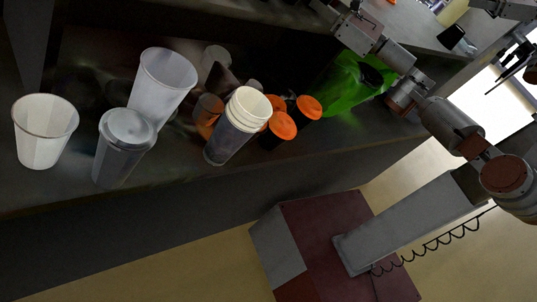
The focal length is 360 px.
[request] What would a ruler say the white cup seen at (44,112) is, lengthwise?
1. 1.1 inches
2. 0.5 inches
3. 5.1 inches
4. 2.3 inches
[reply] 3.
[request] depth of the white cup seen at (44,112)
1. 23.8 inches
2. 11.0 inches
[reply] 1.
